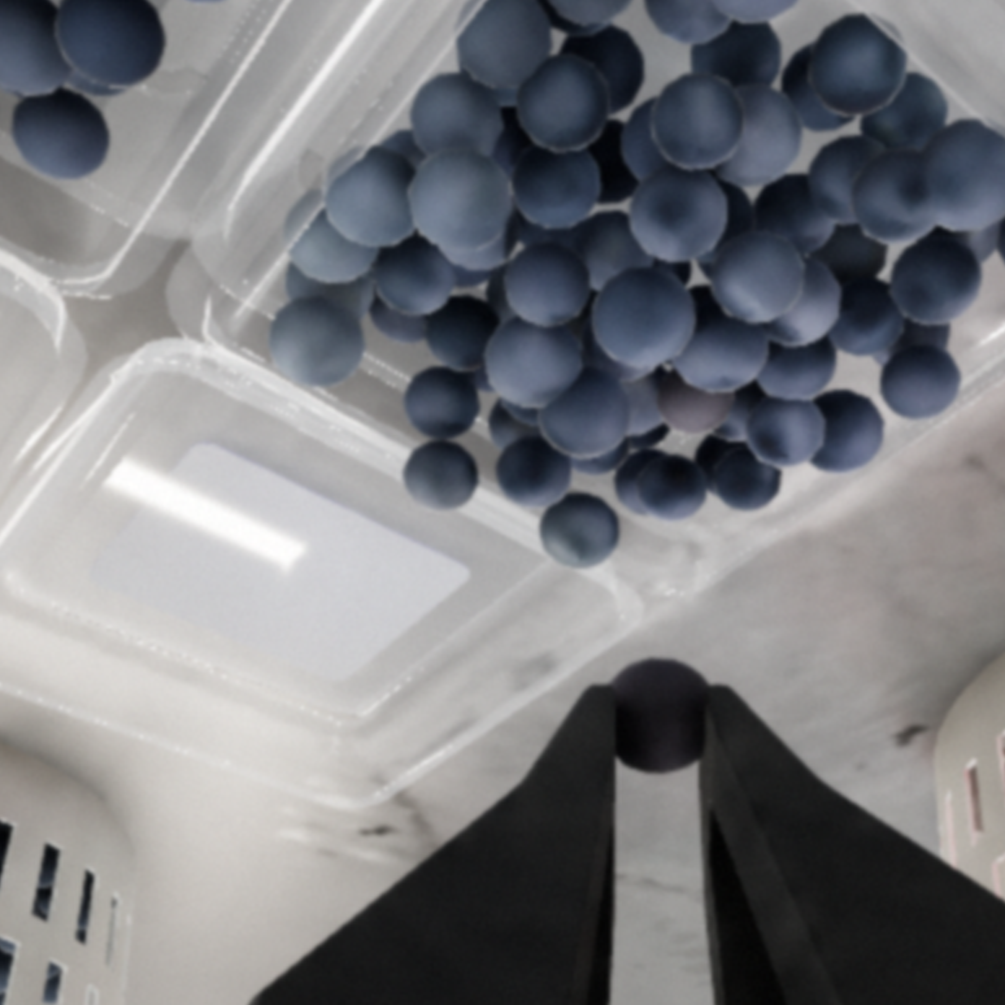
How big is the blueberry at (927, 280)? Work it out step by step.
Real size ≈ 1.3 cm
Opposite edges: (891, 280), (980, 280)
Size in the image = 980 − 891 = 89 px
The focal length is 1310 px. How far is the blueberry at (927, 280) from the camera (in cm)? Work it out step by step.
Distance = focal length × real size ÷ size in the image = 1310 × 1.3 ÷ 89 = 19.1 cm
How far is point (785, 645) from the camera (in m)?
0.316
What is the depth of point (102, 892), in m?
0.354
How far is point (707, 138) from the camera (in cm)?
17.0
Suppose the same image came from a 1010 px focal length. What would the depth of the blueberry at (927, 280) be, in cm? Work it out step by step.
Distance = focal length × real size ÷ size in the image = 1010 × 1.3 ÷ 89 = 14.8 cm
